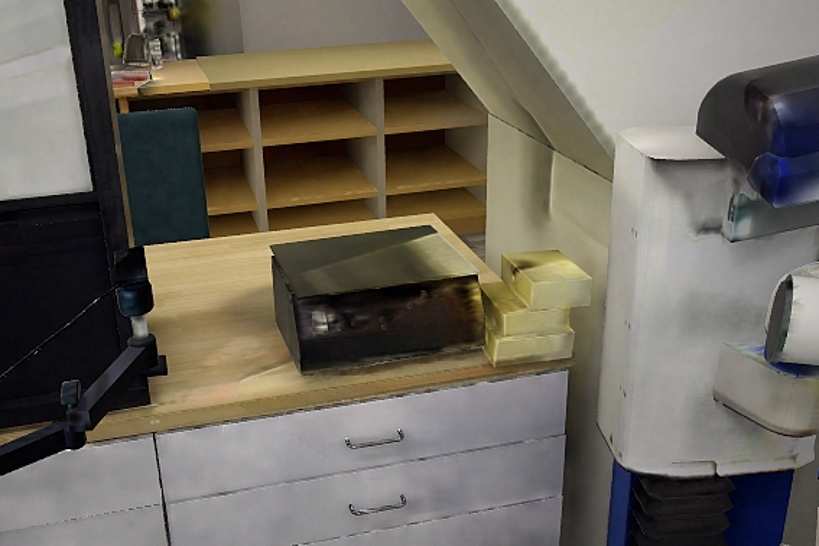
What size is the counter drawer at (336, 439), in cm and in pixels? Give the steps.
Real size ≈ 76.7 cm
Endpoints: (160, 467), (566, 403)
Size in the image = √((566 − 160)² + (467 − 403)²) = 411 px
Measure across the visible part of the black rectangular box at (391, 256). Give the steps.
Real size ≈ 33.7 cm
Endpoints: (283, 272), (454, 248)
Size in the image = √((454 − 283)² + (272 − 248)²) = 173 px
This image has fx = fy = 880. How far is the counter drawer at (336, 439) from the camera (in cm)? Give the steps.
Distance from the camera = focal length × real size / size in the image = 880 × 76.7 / 411 = 164.2 cm
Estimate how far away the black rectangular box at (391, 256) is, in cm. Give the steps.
Distance from the camera = focal length × real size / size in the image = 880 × 33.7 / 173 = 171.4 cm
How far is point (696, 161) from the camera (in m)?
1.21
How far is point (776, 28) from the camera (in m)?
1.55
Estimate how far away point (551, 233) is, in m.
1.98
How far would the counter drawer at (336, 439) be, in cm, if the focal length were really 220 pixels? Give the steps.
Distance from the camera = focal length × real size / size in the image = 220 × 76.7 / 411 = 41.1 cm
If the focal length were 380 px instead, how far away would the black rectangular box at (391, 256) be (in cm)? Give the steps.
Distance from the camera = focal length × real size / size in the image = 380 × 33.7 / 173 = 74.0 cm
